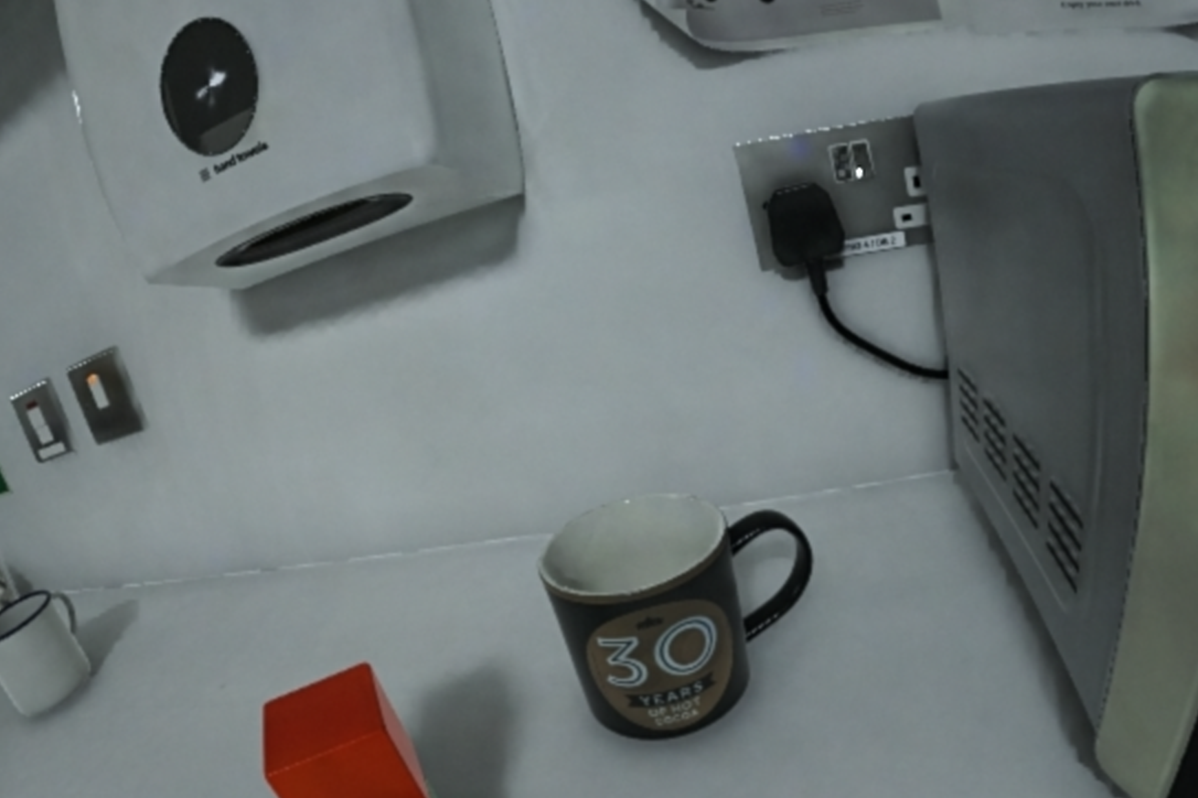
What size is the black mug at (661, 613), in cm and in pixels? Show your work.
Physical span: about 12.8 cm
Opposite edges: (567, 649), (812, 557)
Apparent span = sqrt((812 - 567)^2 + (649 - 557)^2) = 262 px
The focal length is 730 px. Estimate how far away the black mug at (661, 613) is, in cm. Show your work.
Distance = focal length * physical span / apparent span = 730 * 12.8 / 262 = 35.7 cm
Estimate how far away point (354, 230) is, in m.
0.448
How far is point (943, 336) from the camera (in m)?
0.440
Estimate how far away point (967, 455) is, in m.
0.411
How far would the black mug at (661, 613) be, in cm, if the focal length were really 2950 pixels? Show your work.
Distance = focal length * physical span / apparent span = 2950 * 12.8 / 262 = 144.1 cm
